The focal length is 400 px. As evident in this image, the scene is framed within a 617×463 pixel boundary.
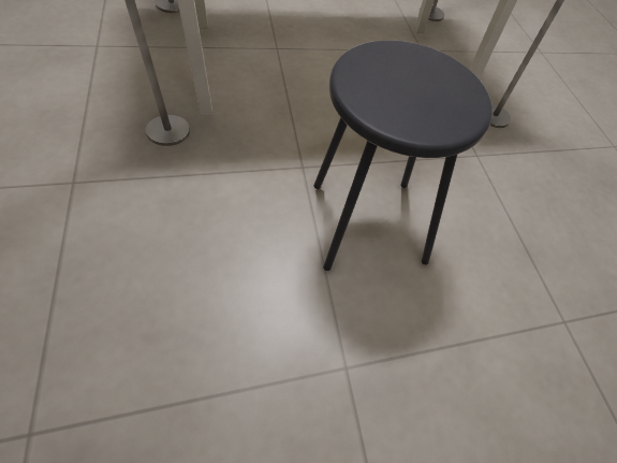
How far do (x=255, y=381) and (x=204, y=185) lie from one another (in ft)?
1.822

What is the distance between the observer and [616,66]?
5.557 feet

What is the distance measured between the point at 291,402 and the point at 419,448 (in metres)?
0.283

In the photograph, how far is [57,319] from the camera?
93.8 cm

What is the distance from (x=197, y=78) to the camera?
46.91 inches

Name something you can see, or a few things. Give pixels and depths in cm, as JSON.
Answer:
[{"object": "stool", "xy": [447, 103], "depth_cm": 71.5}]

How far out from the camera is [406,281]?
1024mm

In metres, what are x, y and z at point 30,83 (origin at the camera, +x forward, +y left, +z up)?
(1.330, 0.823, 0.450)

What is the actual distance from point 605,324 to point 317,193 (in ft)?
2.855

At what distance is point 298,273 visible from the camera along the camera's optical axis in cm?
102.3

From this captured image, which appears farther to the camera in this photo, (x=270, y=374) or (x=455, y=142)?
(x=270, y=374)

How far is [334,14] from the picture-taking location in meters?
1.705

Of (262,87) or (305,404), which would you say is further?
(262,87)

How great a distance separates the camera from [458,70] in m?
0.776

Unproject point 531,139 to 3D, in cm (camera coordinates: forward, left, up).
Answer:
(136.6, -82.7, 34.0)

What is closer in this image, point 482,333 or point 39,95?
point 482,333

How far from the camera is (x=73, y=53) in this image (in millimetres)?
1423

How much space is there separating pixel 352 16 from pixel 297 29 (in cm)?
27.8
